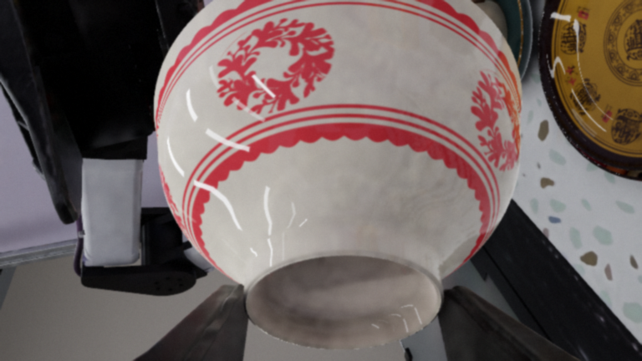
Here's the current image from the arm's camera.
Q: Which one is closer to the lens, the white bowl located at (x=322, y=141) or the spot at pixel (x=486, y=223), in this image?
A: the white bowl located at (x=322, y=141)
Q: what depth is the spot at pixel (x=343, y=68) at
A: roughly 3.7 in
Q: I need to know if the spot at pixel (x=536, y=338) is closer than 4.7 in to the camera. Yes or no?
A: yes
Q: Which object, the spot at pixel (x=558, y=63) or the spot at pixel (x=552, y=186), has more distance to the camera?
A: the spot at pixel (x=552, y=186)
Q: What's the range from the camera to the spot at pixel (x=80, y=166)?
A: roughly 8.7 in
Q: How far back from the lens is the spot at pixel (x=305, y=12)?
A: roughly 3.9 in
